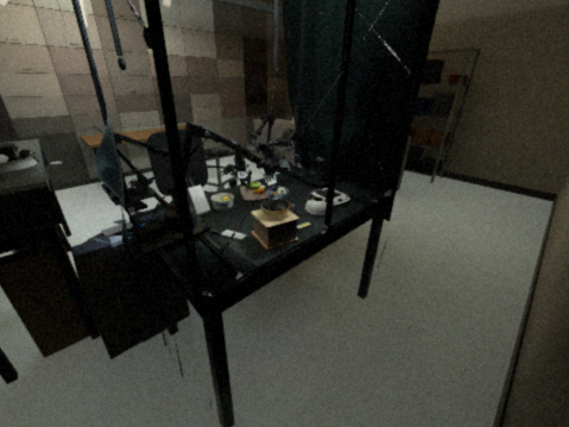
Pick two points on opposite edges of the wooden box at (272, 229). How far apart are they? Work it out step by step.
Real size ≈ 17.5 cm
Edge pixels: (254, 229), (295, 231)
Size in pixels = √((295 - 254)² + (231 - 229)²) = 41 px
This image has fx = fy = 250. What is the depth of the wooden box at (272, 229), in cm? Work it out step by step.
Distance from the camera = focal length × real size / size in pixels = 250 × 17.5 / 41 = 106.7 cm
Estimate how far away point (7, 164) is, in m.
1.15
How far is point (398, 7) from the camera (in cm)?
118.5
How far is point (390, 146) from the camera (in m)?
1.39
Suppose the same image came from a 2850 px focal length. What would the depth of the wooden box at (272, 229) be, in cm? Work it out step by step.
Distance from the camera = focal length × real size / size in pixels = 2850 × 17.5 / 41 = 1216.5 cm
